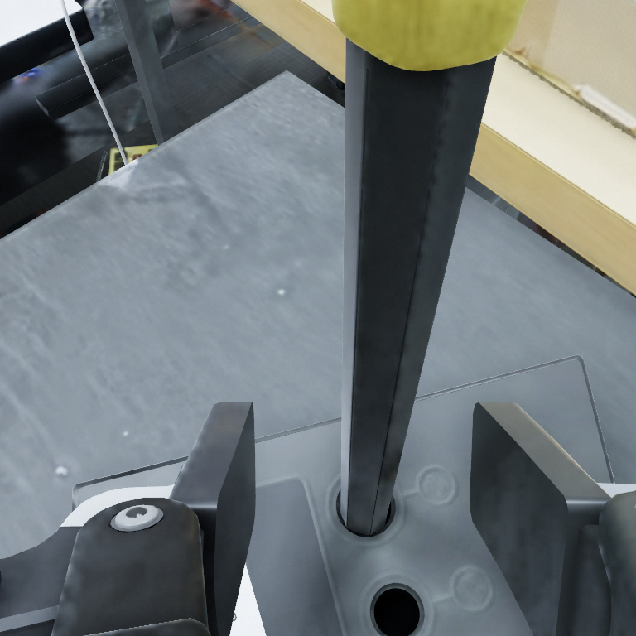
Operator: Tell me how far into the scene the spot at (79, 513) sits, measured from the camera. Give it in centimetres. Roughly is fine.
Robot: 7cm
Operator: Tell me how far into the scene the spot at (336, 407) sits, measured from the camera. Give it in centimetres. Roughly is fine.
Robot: 20cm
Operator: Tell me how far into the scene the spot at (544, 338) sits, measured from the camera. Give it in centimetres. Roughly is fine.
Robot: 21cm
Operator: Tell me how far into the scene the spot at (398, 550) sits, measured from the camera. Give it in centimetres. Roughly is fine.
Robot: 14cm
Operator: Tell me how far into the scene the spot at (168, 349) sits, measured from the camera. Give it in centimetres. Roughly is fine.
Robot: 21cm
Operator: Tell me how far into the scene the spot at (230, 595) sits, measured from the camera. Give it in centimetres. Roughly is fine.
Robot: 8cm
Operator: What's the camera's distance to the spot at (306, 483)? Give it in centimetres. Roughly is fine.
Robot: 14cm
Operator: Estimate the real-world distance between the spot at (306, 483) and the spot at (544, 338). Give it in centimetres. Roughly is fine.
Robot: 11cm
